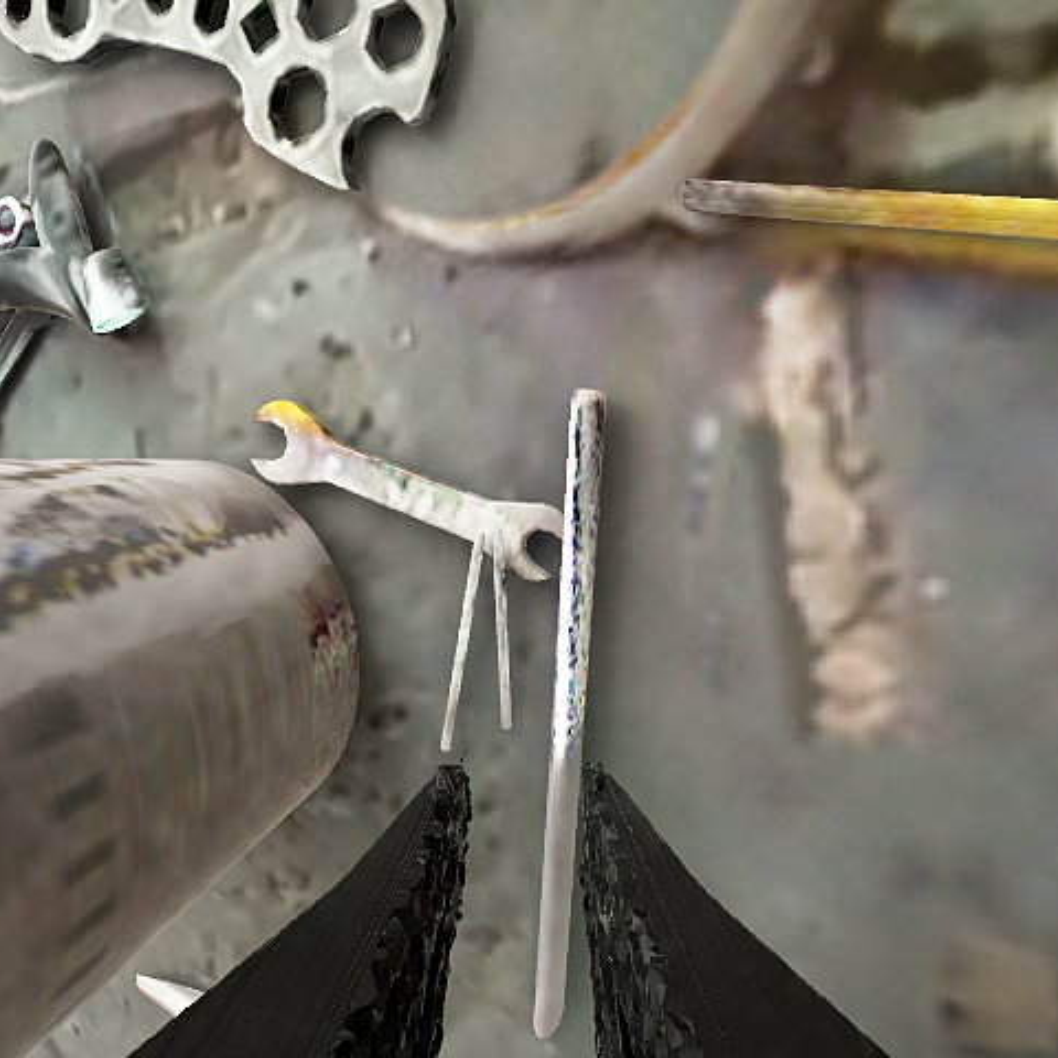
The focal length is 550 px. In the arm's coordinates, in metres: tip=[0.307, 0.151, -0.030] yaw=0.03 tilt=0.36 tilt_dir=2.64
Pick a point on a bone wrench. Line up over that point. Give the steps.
Bone wrench: pixel (404, 89)
Going straight down, the gripper lands at: (564, 724)
Gap right in the picture ≈ -0.043 m
Gap up in the picture ≈ 0.137 m
Picture right, in the arm's axes = (cos(yaw), sin(yaw)) = (cos(0.03), sin(0.03)) = (1.000, 0.030)
Picture up, in the arm's axes = (-sin(yaw), cos(yaw)) = (-0.030, 1.000)
Move = gap right · picture right + gap up · picture up = -0.043 · (1.000, 0.030) + 0.137 · (-0.030, 1.000) = (-0.047, 0.136) m
Goal = tip + move = (0.307, 0.151) + (-0.047, 0.136) = (0.260, 0.287) m
Length of the move = √((-0.047)² + 0.136²) = 0.144 m
Lined up to begin with (within 0.02 m)? 0.144 ≥ 0.02, so no
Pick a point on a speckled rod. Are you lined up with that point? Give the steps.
Speckled rod: pixel (591, 472)
Going straight down, the gripper lands at: (564, 724)
Gap right in the picture ≈ 0.003 m
Gap up in the picture ≈ 0.055 m
Picture right, in the arm's axes = (cos(yaw), sin(yaw)) = (cos(0.03), sin(0.03)) = (1.000, 0.030)
Picture up, in the arm's axes = (-sin(yaw), cos(yaw)) = (-0.030, 1.000)
Move = gap right · picture right + gap up · picture up = 0.003 · (1.000, 0.030) + 0.055 · (-0.030, 1.000) = (0.001, 0.055) m
Goal = tip + move = (0.307, 0.151) + (0.001, 0.055) = (0.308, 0.206) m
Length of the move = √(0.001² + 0.055²) = 0.055 m
Lined up (within 0.02 m)? 0.055 ≥ 0.02, so no
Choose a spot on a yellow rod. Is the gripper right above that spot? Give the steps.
Yellow rod: pixel (851, 210)
Going straight down, the gripper lands at: (564, 724)
Gap right in the picture ≈ 0.046 m
Gap up in the picture ≈ 0.101 m
Picture right, in the arm's axes = (cos(yaw), sin(yaw)) = (cos(0.03), sin(0.03)) = (1.000, 0.030)
Picture up, in the arm's axes = (-sin(yaw), cos(yaw)) = (-0.030, 1.000)
Move = gap right · picture right + gap up · picture up = 0.046 · (1.000, 0.030) + 0.101 · (-0.030, 1.000) = (0.043, 0.102) m
Goal = tip + move = (0.307, 0.151) + (0.043, 0.102) = (0.350, 0.253) m
Length of the move = √(0.043² + 0.102²) = 0.111 m
Lined up (within 0.02 m)? 0.111 ≥ 0.02, so no
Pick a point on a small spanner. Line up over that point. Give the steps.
Small spanner: pixel (309, 452)
Going straight down, the gripper lands at: (564, 724)
Gap right in the picture ≈ -0.072 m
Gap up in the picture ≈ 0.057 m
Picture right, in the arm's axes = (cos(yaw), sin(yaw)) = (cos(0.03), sin(0.03)) = (1.000, 0.030)
Picture up, in the arm's axes = (-sin(yaw), cos(yaw)) = (-0.030, 1.000)
Move = gap right · picture right + gap up · picture up = -0.072 · (1.000, 0.030) + 0.057 · (-0.030, 1.000) = (-0.074, 0.055) m
Goal = tip + move = (0.307, 0.151) + (-0.074, 0.055) = (0.233, 0.206) m
Length of the move = √((-0.074)² + 0.055²) = 0.092 m
Lined up to begin with (within 0.02 m)? 0.092 ≥ 0.02, so no
